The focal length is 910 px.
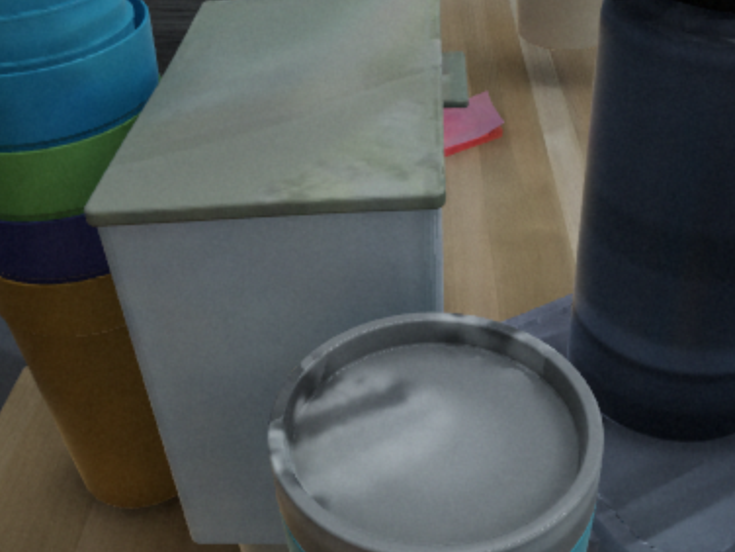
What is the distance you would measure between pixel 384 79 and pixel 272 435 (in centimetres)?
14.8

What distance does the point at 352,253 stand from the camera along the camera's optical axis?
27.1 centimetres

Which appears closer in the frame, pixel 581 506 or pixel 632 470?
pixel 581 506

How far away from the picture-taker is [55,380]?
1.288ft

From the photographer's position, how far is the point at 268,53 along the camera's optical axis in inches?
13.88

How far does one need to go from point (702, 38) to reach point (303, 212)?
13.5cm

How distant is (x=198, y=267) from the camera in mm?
277

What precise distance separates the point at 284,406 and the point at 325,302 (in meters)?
0.058

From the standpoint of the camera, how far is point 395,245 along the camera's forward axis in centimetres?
26.9

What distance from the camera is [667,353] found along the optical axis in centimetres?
34.6

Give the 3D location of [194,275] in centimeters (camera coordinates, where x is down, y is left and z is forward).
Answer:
(0.0, 5.3, 27.9)

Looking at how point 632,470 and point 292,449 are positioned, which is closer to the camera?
point 292,449

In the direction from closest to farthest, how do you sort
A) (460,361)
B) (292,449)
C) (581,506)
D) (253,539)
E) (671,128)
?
(581,506), (292,449), (460,361), (671,128), (253,539)

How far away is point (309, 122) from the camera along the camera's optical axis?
0.977ft

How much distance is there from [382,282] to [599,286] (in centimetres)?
11.6

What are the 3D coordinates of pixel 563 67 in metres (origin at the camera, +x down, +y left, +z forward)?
(-0.191, -0.181, 0.823)

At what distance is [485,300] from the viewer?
56.2 centimetres
